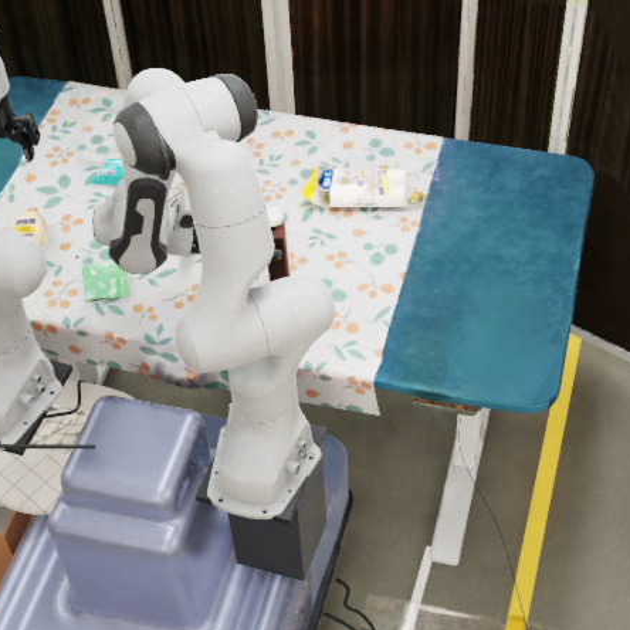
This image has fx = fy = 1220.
estimated 3D distance, the green packet at [112, 281] to the white garbage bag rolls at [382, 193] ... 0.6 metres
the white garbage bag rolls real-world length ... 0.2 metres
